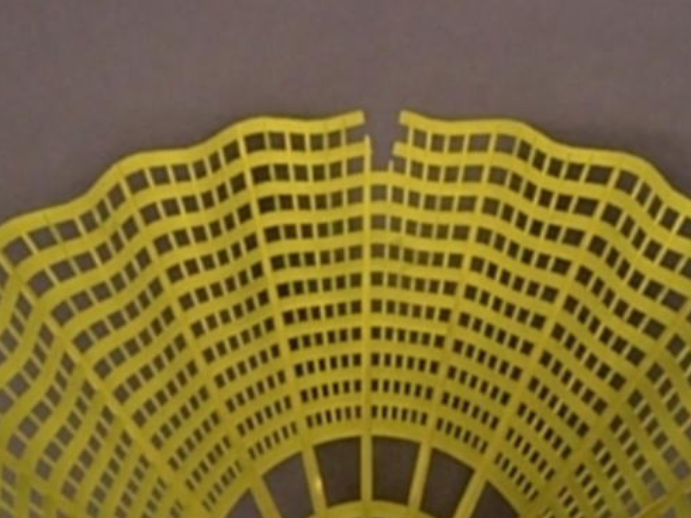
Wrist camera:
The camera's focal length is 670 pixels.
Question: Compute the depth of the spot at pixel <366, 197> in camera coordinates.
(A) 0.028m (B) 0.044m (C) 0.068m (D) 0.105m
Answer: C

Question: Can you tell how far the spot at pixel <193, 424> is from the camera?
(A) 0.066m (B) 0.043m
Answer: A

Question: How far from the camera would you say the spot at pixel <33, 235> is?
(A) 0.119m (B) 0.028m (C) 0.074m (D) 0.045m
Answer: C

Question: Between the spot at pixel <193, 424> and the spot at pixel <9, 75>, how far is it?
(A) 0.039m (B) 0.055m
Answer: A

Question: Please tell me the depth of the spot at pixel <484, 293> as seen from the camera.
(A) 0.213m (B) 0.124m (C) 0.072m (D) 0.042m
Answer: C

Question: Not the pixel distance, the real one: how far is the spot at pixel <366, 197> from the spot at pixel <429, 363>?
(A) 0.020m (B) 0.042m
Answer: A

Question: Depth reading at the spot at pixel <429, 363>?
(A) 0.047m (B) 0.020m (C) 0.031m (D) 0.073m
Answer: D

